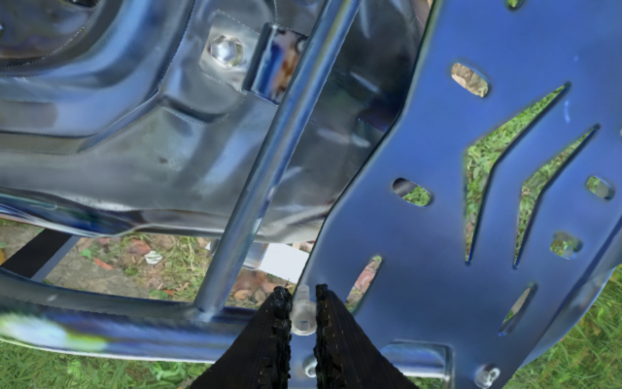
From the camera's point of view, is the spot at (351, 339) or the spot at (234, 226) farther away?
the spot at (234, 226)
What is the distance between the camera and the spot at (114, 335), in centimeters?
15 cm
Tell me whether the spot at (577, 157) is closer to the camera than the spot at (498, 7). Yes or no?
no
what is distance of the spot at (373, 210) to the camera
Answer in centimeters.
16 cm
